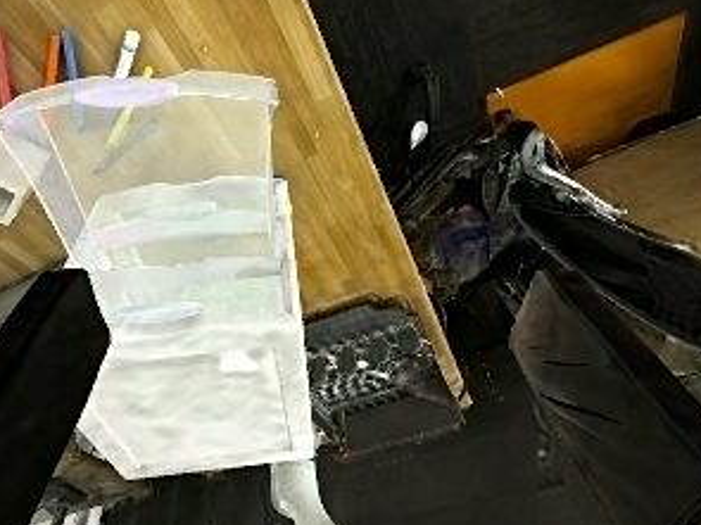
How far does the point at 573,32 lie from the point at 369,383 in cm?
126.3

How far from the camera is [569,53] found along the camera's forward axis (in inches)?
54.01

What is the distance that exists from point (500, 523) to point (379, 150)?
3.770 ft

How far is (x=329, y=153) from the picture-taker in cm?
59.7

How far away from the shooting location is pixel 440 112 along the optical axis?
1.427 m

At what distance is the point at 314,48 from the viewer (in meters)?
0.482

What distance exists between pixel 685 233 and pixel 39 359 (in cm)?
183.2

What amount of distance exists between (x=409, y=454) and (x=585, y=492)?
430 millimetres

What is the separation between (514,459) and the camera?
4.080 ft

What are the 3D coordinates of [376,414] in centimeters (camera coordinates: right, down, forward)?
(4.0, 35.9, 106.2)

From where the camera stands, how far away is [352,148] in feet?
1.970

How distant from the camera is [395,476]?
4.272ft

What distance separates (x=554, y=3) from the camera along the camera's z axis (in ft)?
4.071

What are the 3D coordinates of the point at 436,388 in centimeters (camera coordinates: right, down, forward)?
(18.3, 28.9, 106.1)

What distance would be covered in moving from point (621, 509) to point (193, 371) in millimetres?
408

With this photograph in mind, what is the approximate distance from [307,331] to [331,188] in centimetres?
37.1

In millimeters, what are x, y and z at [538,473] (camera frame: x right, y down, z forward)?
(457, 530, 1209)

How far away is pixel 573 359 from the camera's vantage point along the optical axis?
72mm
